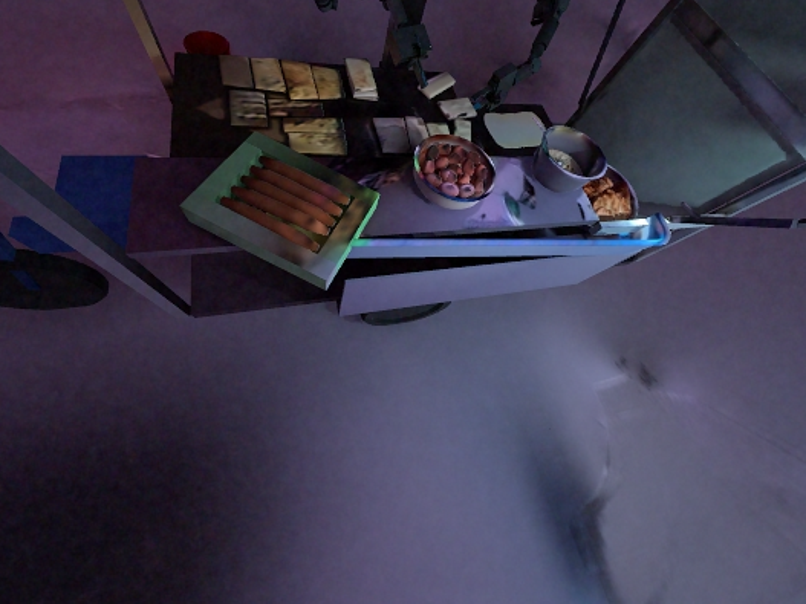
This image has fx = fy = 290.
Prompt: In this image, is the green rectangular tray @ (299, 190) narrower than 81 centimeters?
[1] No
[2] Yes
Response: 2

Prompt: what is distance of the green rectangular tray @ (299, 190) to the camera
[1] 160.9 centimeters
[2] 73.4 centimeters
Response: 2

Prompt: The dark flat slab @ (190, 127) is how far from the camera?
[1] 140.8 centimeters
[2] 88.8 centimeters
Response: 2

